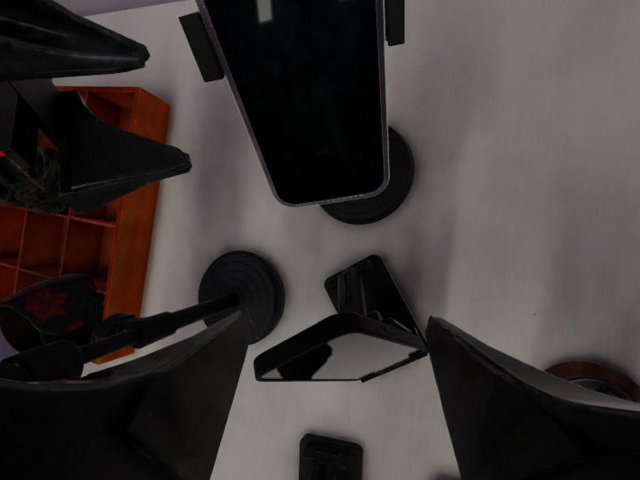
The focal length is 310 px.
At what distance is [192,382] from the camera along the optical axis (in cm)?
9.2

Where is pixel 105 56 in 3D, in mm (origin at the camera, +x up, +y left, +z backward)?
(82, 95, -141)

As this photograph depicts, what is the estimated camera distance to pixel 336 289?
1.053 ft

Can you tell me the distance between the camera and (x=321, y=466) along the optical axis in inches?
12.01

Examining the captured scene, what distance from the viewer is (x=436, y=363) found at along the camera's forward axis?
0.423ft

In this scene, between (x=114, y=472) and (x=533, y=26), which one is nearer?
(x=114, y=472)

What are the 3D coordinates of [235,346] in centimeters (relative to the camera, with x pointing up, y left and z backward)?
(-4.4, 3.5, -12.7)

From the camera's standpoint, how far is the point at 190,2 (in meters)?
0.43

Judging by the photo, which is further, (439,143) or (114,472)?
(439,143)

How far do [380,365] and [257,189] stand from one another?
0.25 m

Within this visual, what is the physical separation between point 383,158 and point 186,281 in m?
0.33

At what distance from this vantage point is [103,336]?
0.24 meters

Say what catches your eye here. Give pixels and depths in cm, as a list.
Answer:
- phone (367, 351): 20.7 cm

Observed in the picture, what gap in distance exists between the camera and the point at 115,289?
38.9cm

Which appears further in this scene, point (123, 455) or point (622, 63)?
point (622, 63)

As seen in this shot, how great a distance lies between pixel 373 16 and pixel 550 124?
24.8 cm

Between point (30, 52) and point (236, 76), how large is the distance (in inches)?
3.19

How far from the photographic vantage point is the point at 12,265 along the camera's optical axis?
17.46 inches
